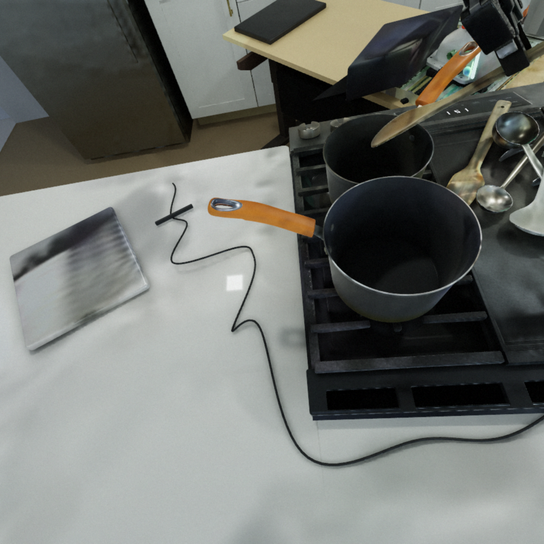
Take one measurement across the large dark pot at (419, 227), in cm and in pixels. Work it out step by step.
True size: about 17.5 cm
Edge pixels: (341, 195), (355, 312)
Size in pixels = sqrt((355 - 341)^2 + (312 - 195)^2) = 118 px
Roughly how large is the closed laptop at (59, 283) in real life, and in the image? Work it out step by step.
True size: about 26.0 cm
Edge pixels: (18, 304), (132, 247)
Size in pixels = sqrt((132 - 18)^2 + (304 - 247)^2) = 127 px
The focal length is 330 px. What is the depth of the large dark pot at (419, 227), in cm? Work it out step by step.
Depth = focal length * true size / size in pixels = 330 * 17.5 / 118 = 48.9 cm
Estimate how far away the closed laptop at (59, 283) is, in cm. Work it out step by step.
Depth = focal length * true size / size in pixels = 330 * 26.0 / 127 = 67.6 cm
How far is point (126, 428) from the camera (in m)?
0.538
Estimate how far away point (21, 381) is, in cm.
62.0
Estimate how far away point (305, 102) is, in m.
1.398
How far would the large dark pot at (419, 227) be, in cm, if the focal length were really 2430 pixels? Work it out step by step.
Depth = focal length * true size / size in pixels = 2430 * 17.5 / 118 = 360.4 cm
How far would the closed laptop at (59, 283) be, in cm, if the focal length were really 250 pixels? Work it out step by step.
Depth = focal length * true size / size in pixels = 250 * 26.0 / 127 = 51.2 cm
